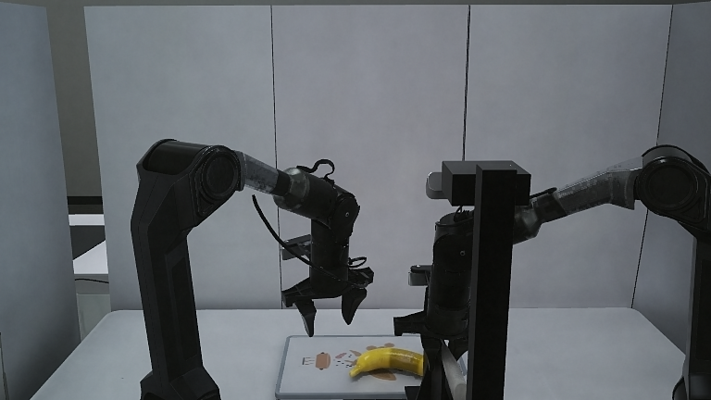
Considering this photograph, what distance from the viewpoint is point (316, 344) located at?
1.25m

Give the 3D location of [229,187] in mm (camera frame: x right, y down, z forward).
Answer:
(-135, -13, 684)

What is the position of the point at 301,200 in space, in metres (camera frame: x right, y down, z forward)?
(-0.069, 0.001, 0.812)

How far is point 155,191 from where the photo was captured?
66.0 cm

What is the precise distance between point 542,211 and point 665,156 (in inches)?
5.74

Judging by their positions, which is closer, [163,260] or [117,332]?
[163,260]

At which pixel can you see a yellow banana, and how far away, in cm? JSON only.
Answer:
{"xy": [375, 363], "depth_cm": 114.4}

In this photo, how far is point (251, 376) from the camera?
1158 millimetres

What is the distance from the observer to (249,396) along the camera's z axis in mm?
1091

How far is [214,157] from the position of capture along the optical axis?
66.1 centimetres

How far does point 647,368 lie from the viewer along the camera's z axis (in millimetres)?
1182

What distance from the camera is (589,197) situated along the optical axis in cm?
72.1

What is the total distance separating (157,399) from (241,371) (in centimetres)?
45.3

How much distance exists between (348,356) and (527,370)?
33.0 centimetres

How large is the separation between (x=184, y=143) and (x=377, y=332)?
0.76 metres

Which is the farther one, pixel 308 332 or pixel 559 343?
pixel 559 343

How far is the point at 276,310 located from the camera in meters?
1.44
